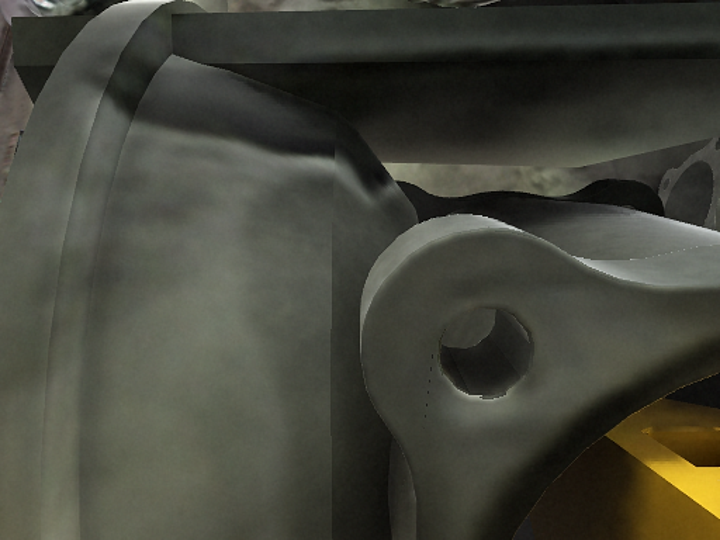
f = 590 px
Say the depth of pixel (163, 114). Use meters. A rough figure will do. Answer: 0.07 m.
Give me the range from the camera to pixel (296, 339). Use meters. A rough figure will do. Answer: 0.07 m.
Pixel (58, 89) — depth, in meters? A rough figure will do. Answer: 0.06 m.
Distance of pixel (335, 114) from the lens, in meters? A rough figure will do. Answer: 0.10 m.
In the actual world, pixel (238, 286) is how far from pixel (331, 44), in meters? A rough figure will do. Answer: 0.04 m.
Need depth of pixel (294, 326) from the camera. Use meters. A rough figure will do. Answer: 0.07 m.
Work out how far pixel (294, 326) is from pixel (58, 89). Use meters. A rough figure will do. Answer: 0.04 m.
